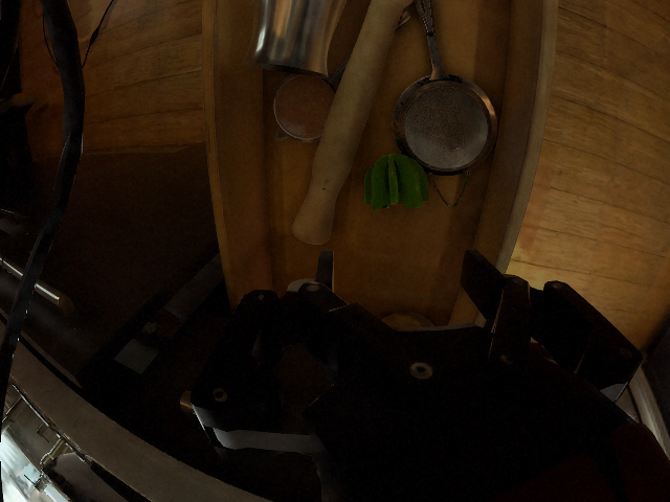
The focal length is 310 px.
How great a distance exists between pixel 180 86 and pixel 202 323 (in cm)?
100.0

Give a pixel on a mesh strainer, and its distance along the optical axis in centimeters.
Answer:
(442, 140), 21.7 centimeters

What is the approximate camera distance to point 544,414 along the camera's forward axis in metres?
0.035

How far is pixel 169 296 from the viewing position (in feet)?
0.885

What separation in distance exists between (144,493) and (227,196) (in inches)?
9.98

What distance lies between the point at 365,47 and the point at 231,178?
0.553 feet

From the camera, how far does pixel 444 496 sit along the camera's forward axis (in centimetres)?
3.1

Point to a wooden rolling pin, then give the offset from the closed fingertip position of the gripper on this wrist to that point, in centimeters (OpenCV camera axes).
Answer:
(320, 218), offset (-4.9, -3.8, 13.9)

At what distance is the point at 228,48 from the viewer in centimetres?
21.9

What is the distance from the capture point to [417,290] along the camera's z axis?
1.204ft

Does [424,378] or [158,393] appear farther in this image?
[158,393]

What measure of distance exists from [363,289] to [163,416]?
0.269m

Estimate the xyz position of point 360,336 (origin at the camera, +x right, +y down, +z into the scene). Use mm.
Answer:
(7, 24, 85)

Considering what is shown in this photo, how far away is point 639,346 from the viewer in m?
0.928

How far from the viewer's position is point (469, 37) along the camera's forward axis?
0.718 feet

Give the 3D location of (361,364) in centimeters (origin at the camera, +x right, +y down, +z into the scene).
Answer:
(0.8, 3.3, 8.5)

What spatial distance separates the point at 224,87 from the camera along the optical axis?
9.08 inches

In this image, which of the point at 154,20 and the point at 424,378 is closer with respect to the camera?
the point at 424,378

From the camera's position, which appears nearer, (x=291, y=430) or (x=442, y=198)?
(x=291, y=430)
